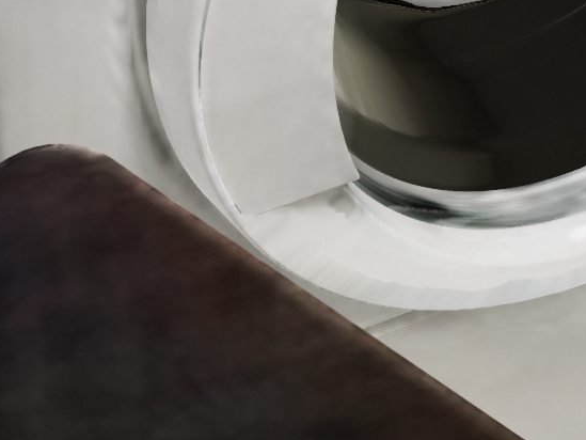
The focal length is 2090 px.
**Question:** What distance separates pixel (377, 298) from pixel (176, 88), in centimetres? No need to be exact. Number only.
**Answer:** 19

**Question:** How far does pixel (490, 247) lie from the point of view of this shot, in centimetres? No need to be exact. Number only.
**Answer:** 111

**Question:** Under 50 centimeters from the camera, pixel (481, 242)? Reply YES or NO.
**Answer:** NO

